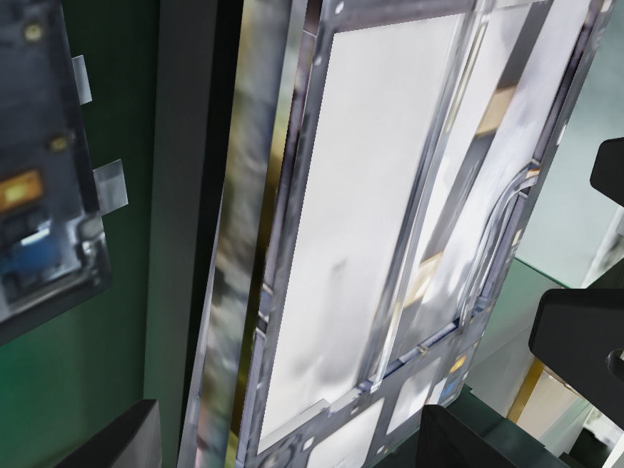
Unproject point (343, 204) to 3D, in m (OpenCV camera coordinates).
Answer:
(0.008, -0.008, 0.179)

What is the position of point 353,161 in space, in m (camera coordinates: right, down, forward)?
(0.010, -0.018, 0.172)

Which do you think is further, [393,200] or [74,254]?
[393,200]

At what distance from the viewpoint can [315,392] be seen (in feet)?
0.736

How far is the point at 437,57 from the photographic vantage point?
6.91 inches

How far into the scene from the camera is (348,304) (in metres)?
0.210

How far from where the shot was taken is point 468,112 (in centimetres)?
20.3

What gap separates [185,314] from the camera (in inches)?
8.67

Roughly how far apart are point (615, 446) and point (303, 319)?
1.338 metres

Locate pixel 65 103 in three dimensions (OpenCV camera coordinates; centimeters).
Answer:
(-4.3, -2.3, 12.1)

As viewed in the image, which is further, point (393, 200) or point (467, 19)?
point (393, 200)

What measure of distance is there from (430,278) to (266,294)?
0.303 ft

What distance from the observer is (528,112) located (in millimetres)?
235

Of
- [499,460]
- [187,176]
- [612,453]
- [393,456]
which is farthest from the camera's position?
[612,453]

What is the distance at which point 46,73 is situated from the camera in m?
0.116

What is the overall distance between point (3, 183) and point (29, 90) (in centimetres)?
1.7

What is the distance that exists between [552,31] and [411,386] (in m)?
0.144

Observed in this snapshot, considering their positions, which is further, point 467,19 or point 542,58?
point 542,58

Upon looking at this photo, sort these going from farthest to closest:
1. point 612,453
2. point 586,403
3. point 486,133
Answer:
point 612,453, point 586,403, point 486,133

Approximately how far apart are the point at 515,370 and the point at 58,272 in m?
0.626

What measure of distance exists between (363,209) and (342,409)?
0.084 meters

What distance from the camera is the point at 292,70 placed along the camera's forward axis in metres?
0.141

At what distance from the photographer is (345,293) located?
0.204m
